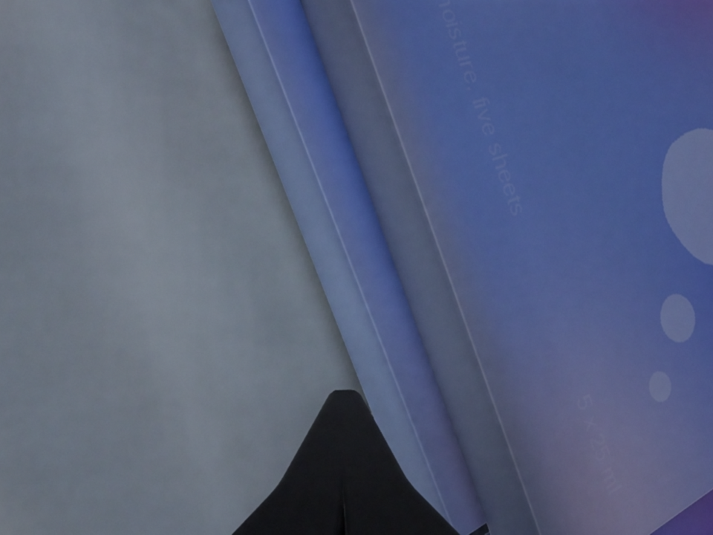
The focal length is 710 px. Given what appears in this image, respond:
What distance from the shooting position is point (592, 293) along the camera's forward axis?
0.142 m

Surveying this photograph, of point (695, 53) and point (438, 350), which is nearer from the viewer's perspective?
point (438, 350)

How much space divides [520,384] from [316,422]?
0.160ft

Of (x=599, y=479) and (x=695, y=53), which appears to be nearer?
(x=599, y=479)

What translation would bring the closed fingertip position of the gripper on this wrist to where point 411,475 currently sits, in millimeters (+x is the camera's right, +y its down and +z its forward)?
(14, 20, 34)

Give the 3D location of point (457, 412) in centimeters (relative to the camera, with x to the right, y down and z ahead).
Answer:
(2.0, 2.9, 14.2)

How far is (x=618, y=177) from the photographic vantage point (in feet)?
0.488

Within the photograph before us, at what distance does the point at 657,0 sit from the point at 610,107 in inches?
1.21

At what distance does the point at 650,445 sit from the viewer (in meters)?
0.145

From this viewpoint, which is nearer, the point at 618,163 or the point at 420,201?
the point at 420,201

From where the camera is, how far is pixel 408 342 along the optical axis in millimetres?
145

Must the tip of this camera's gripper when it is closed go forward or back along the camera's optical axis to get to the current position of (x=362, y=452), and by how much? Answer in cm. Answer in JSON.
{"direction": "back", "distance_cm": 2.9}

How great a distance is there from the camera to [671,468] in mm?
146

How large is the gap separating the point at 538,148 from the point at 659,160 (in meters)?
0.033

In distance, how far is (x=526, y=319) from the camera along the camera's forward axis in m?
0.135

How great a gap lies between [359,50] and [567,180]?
0.049 meters

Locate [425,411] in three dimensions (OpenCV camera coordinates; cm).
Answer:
(1.4, 2.9, 14.5)

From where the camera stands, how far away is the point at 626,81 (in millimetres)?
152

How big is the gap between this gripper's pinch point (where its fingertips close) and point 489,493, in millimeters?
42

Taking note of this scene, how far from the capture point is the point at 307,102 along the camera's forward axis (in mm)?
141

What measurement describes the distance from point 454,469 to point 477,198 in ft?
0.185

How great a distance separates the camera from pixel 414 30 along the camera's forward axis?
131 millimetres

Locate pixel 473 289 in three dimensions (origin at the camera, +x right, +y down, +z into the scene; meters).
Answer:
(0.022, 0.004, 0.131)

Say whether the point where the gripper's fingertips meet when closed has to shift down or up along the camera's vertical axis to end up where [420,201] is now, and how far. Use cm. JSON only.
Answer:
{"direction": "up", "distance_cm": 3.7}
